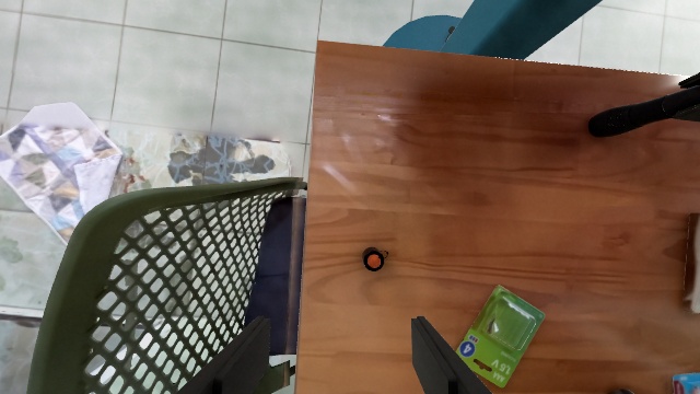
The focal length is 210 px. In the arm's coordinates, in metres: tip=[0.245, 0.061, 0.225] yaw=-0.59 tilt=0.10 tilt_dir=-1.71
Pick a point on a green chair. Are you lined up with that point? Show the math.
Green chair: pixel (79, 298)
Going straight down, the gripper lands at: (340, 251)
Offset right in the image ≈ -0.286 m
Offset up in the image ≈ -0.036 m
Image right, in the arm's axes = (cos(yaw), sin(yaw)) = (cos(-0.59), sin(-0.59)) = (0.831, -0.556)
Image up, in the arm's axes = (-sin(yaw), cos(yaw)) = (0.556, 0.831)
Move = offset right × image right + offset up × image up = -0.286 × (0.831, -0.556) + (-0.036) × (0.556, 0.831) = (-0.258, 0.129) m
Goal = tip + move = (0.245, 0.061) + (-0.258, 0.129) = (-0.013, 0.190) m
Distance to move = √((-0.258)² + 0.129²) = 0.288 m
Lined up (within 0.02 m)? 0.288 ≥ 0.02, so no
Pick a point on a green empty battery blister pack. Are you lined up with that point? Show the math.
Green empty battery blister pack: pixel (505, 325)
Going straight down, the gripper lands at: (340, 251)
Offset right in the image ≈ 0.221 m
Offset up in the image ≈ -0.098 m
Image right, in the arm's axes = (cos(yaw), sin(yaw)) = (cos(-0.59), sin(-0.59)) = (0.831, -0.556)
Image up, in the arm's axes = (-sin(yaw), cos(yaw)) = (0.556, 0.831)
Move = offset right × image right + offset up × image up = 0.221 × (0.831, -0.556) + (-0.098) × (0.556, 0.831) = (0.129, -0.204) m
Goal = tip + move = (0.245, 0.061) + (0.129, -0.204) = (0.374, -0.143) m
Distance to move = √(0.129² + (-0.204)²) = 0.241 m
Lined up (within 0.02 m)? 0.241 ≥ 0.02, so no
